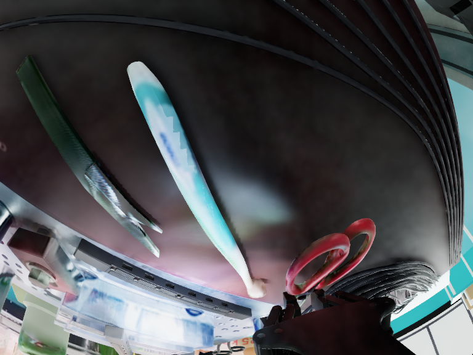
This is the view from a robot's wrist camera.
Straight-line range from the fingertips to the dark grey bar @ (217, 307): 10.1 cm.
